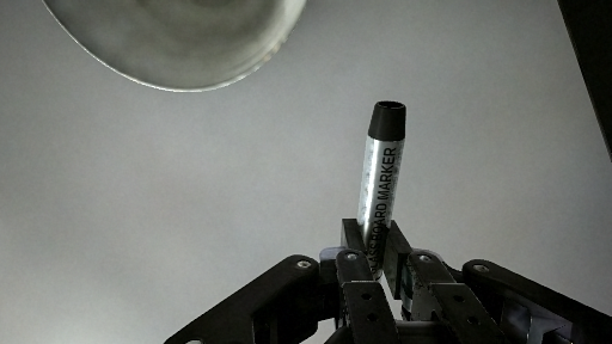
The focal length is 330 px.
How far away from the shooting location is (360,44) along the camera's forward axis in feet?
0.660

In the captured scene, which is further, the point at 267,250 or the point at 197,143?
the point at 267,250

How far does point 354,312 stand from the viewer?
8.6 centimetres

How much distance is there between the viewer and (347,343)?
85 mm

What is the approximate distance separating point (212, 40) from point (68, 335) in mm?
365

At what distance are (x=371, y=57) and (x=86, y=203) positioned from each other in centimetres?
25.2

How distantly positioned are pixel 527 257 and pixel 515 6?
19.1 centimetres

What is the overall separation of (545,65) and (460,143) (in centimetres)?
6.6

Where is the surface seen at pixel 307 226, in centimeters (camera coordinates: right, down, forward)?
(0.1, 4.4, 26.6)

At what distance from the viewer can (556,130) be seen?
217 mm

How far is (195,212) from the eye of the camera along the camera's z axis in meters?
0.268

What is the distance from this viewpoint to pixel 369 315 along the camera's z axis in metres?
0.085

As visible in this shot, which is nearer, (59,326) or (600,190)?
(600,190)

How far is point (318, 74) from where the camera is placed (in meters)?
0.211

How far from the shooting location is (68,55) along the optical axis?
21.7cm

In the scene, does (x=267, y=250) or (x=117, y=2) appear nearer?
(x=117, y=2)

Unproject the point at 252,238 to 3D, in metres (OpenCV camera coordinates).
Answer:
(-0.045, 0.056, 0.276)
